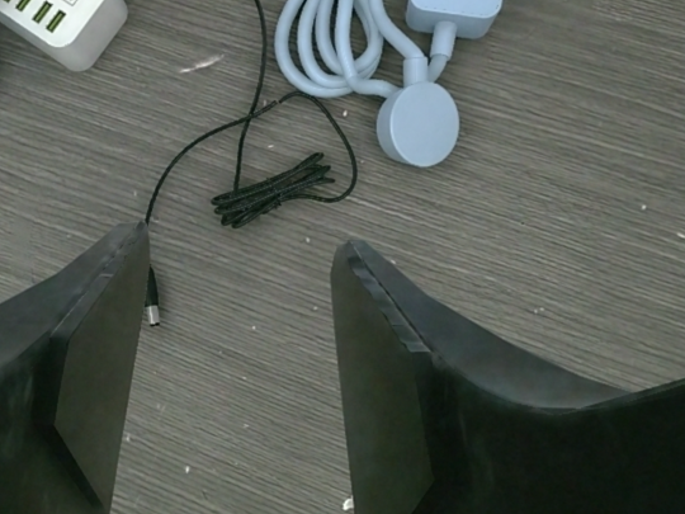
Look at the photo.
Q1. Is the surface at (x=516, y=457) nearer the camera than the white power strip seen at (x=52, y=1), or is it the reverse?
A: the white power strip seen at (x=52, y=1)
B: the surface at (x=516, y=457)
A1. B

Q2. At what distance from the camera does the surface at (x=633, y=132) appear?
A: 74.3 cm
B: 37.2 cm
A2. B

Q3. Say the depth of the surface at (x=161, y=164).
A: 7.7 cm
B: 36.2 cm
C: 12.9 cm
D: 21.6 cm
A3. B

Q4. Depth estimate for the surface at (x=227, y=394), please.
A: 14.6 cm
B: 34.6 cm
C: 22.5 cm
A4. B

Q5. From where this photo was taken, how far away is the surface at (x=13, y=41)?
A: 19.7 cm
B: 37.0 cm
A5. B

Q6. Check whether the distance from the camera to the surface at (x=278, y=410) is below 20 cm.
A: Yes
B: No
A6. B

